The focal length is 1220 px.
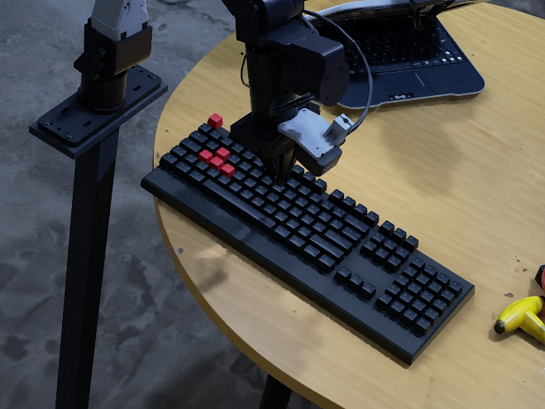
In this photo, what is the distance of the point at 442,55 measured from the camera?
6.405ft

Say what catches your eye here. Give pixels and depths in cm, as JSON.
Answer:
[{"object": "laptop screen", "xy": [356, 11], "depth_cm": 175.6}, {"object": "black keyboard", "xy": [205, 184], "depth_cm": 162.6}]

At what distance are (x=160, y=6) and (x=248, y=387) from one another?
1262mm

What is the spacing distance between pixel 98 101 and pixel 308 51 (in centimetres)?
41.5

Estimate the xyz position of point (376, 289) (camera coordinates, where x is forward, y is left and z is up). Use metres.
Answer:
(1.557, -0.133, -0.108)

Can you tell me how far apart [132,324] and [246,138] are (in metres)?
1.05

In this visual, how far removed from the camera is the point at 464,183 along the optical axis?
177.1 cm

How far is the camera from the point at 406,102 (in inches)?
73.32

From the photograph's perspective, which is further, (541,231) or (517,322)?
(541,231)

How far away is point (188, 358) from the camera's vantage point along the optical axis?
7.919 ft

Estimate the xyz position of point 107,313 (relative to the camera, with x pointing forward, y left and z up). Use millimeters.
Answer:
(2462, 331, -219)

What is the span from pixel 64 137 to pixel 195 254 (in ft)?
0.82

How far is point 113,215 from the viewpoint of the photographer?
104.80 inches

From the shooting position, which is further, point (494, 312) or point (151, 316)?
point (151, 316)

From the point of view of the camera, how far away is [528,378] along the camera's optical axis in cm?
152.2

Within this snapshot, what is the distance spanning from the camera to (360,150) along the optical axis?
178.5 centimetres

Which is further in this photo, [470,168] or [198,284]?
[470,168]

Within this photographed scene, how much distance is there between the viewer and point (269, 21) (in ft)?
4.54
